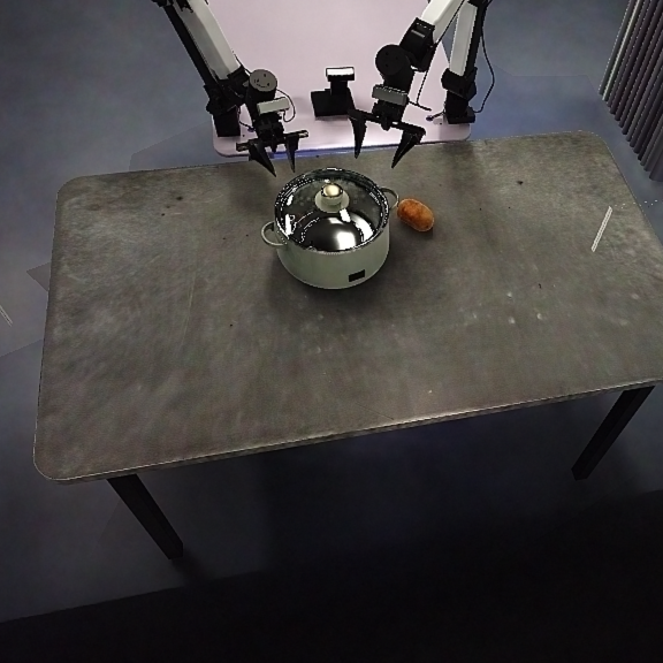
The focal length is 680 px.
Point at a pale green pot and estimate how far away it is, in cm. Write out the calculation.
Location: (371, 256)
Edges: (277, 253), (387, 253)
Span in the image = 387 − 277 = 110 px
Real span ≈ 23.4 cm
Depth = focal length × real span / span in the image = 680 × 23.4 / 110 = 144.7 cm
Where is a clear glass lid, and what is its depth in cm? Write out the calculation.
Location: (313, 205)
Edges: (274, 210), (389, 210)
Span in the image = 389 − 274 = 115 px
Real span ≈ 23.7 cm
Depth = focal length × real span / span in the image = 680 × 23.7 / 115 = 140.1 cm
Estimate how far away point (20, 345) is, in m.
2.19
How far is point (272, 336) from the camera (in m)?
1.40
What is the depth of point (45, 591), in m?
1.79
